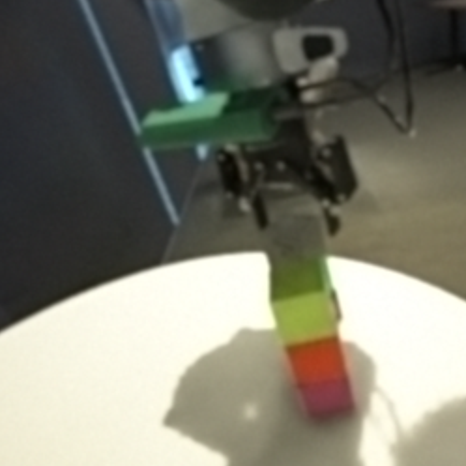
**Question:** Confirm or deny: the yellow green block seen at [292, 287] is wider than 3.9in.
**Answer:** no

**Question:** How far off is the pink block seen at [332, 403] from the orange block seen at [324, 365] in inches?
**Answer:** 2.1in

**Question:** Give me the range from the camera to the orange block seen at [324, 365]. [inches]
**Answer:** 14.9in

